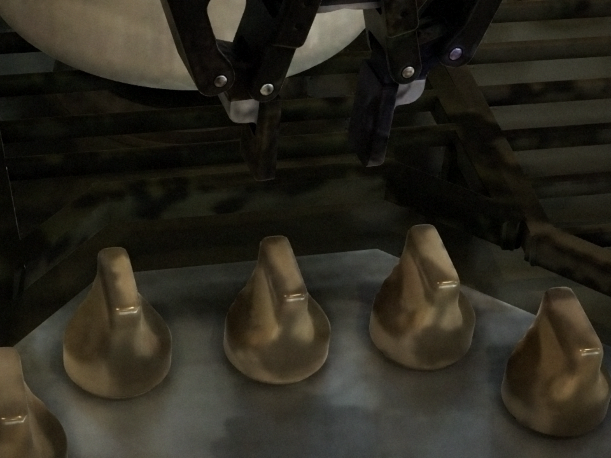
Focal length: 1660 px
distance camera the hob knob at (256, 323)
66.5 cm
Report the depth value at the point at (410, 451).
65.2 cm
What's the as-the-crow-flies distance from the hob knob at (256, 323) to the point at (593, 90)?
22.3 cm
